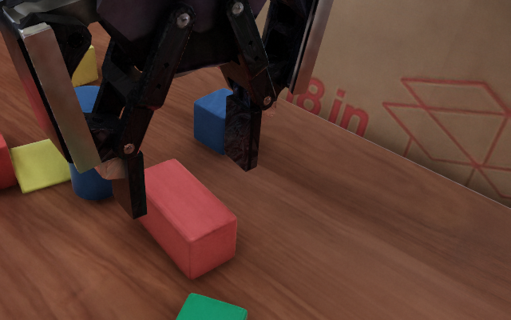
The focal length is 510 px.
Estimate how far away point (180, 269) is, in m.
0.26
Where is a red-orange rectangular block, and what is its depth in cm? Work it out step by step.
Position in the image: (175, 195)
Endpoints: (156, 240), (212, 193)
Size in the image = √((212 - 156)² + (240 - 193)²) = 73 px
True size ≈ 4.0 cm
Distance from the camera = focal length · true size / size in the image = 510 · 4.0 / 73 = 27.9 cm
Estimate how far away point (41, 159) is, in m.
0.31
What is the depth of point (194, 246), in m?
0.24
